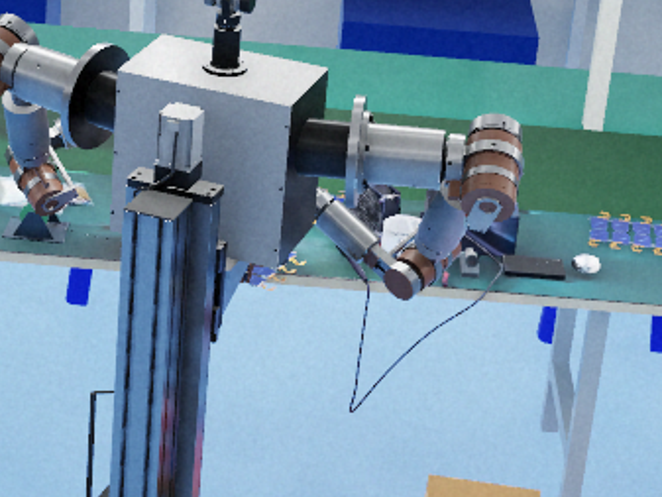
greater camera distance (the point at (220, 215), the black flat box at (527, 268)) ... The black flat box at (527, 268)
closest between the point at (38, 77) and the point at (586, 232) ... The point at (38, 77)
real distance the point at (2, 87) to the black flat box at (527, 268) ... 1.11 metres
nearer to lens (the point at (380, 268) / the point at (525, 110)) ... The point at (380, 268)
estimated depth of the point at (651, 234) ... 4.24 metres
